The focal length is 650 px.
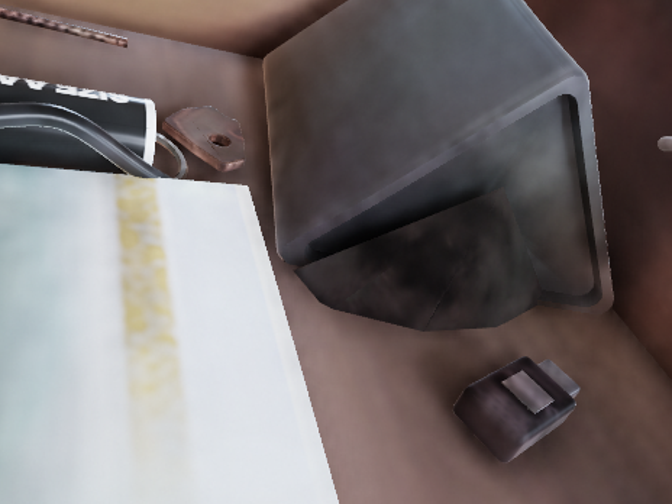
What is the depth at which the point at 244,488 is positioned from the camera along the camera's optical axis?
2.78 inches

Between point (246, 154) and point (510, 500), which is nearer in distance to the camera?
point (510, 500)

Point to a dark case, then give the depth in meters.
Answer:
(427,181), 0.111 meters

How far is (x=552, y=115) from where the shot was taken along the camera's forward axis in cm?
10.6

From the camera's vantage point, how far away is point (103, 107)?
105mm

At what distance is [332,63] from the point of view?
0.468 ft

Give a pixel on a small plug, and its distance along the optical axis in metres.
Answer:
[490, 407], 0.090 metres

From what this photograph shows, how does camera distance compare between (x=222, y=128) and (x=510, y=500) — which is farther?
(x=222, y=128)

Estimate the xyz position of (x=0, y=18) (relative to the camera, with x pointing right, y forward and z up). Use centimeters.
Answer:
(-7.5, 15.0, 5.2)

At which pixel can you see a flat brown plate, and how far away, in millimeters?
[210,125], 134 millimeters

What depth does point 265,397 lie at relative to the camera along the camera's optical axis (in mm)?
81

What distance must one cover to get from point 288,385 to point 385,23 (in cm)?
9.0

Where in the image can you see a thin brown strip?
[48, 25]

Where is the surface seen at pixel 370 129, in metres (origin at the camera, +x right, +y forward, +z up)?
(0.006, 0.118, 0.022)

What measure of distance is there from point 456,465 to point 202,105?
9.9cm

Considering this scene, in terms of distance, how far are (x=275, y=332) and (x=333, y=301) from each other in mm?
19

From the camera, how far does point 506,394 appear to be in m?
0.093

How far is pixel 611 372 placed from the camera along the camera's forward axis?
117 millimetres

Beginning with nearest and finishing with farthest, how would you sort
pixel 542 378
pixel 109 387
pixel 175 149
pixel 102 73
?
pixel 109 387, pixel 542 378, pixel 175 149, pixel 102 73

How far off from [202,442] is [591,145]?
7.7 cm

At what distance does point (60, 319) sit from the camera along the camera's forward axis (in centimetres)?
8.1
